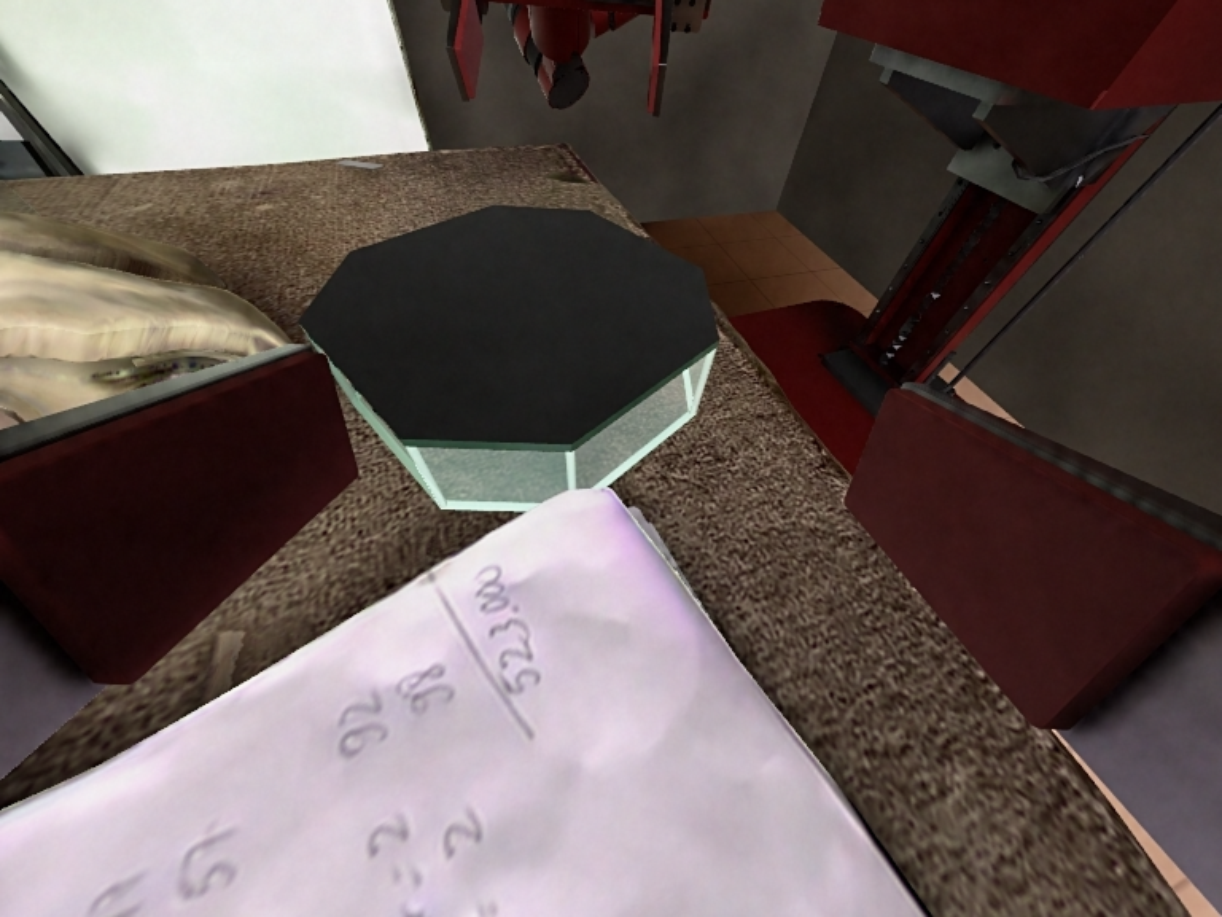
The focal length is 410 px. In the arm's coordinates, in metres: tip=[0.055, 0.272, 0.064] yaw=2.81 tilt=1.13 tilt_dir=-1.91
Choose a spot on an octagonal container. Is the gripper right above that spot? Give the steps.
Octagonal container: at (462, 336)
Where the gripper would land: (598, 562)
Offset right in the image ≈ -0.051 m
Offset up in the image ≈ 0.069 m
Image right, in the arm's axes = (cos(yaw), sin(yaw)) = (cos(2.81), sin(2.81)) = (-0.946, 0.326)
Image up, in the arm's axes = (-sin(yaw), cos(yaw)) = (-0.326, -0.946)
Move = offset right × image right + offset up × image up = -0.051 × (-0.946, 0.326) + 0.069 × (-0.326, -0.946) = (0.026, -0.082) m
Target = tip + move = (0.055, 0.272) + (0.026, -0.082) = (0.081, 0.190) m
Length of the move = √(0.026² + (-0.082)²) = 0.086 m
Lined up (within 0.02 m)? 0.086 ≥ 0.02, so no
